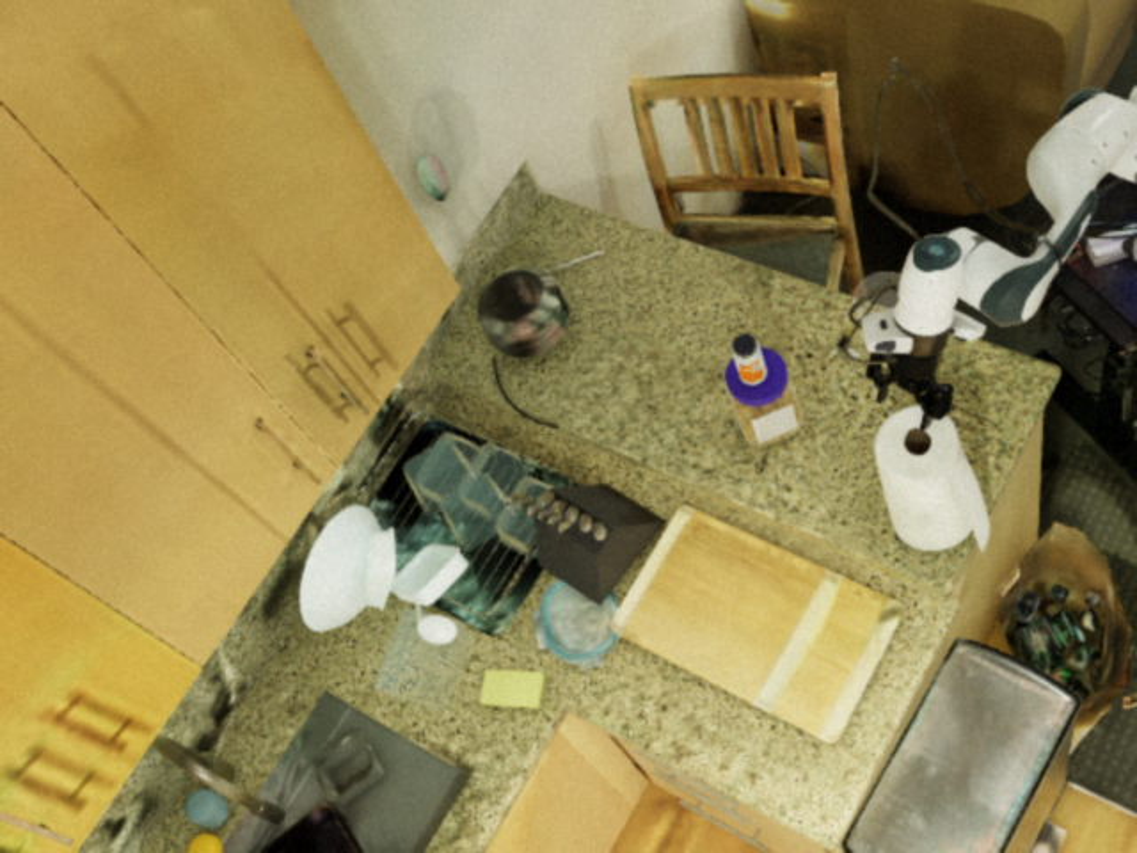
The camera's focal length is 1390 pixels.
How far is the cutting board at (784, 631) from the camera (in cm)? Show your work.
True size ≈ 47.7 cm
Opposite edges: (646, 561), (870, 675)
Size in pixels = √((870 − 646)² + (675 − 561)²) = 251 px
Distance = focal length × true size / size in pixels = 1390 × 47.7 / 251 = 264.2 cm
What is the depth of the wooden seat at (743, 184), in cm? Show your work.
True size ≈ 46.7 cm
Opposite edges: (655, 197), (845, 171)
Size in pixels = √((845 − 655)² + (197 − 171)²) = 192 px
Distance = focal length × true size / size in pixels = 1390 × 46.7 / 192 = 338.1 cm
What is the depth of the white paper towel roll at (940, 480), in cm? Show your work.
True size ≈ 15.1 cm
Opposite edges: (885, 496), (973, 471)
Size in pixels = √((973 − 885)² + (496 − 471)²) = 91 px
Distance = focal length × true size / size in pixels = 1390 × 15.1 / 91 = 230.6 cm
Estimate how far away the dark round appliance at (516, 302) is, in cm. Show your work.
True size ≈ 19.0 cm
Opposite edges: (497, 273), (548, 350)
Size in pixels = √((548 − 497)² + (350 − 273)²) = 92 px
Distance = focal length × true size / size in pixels = 1390 × 19.0 / 92 = 287.1 cm
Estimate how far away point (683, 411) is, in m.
2.747
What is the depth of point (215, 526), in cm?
211.7
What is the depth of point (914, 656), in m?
2.511
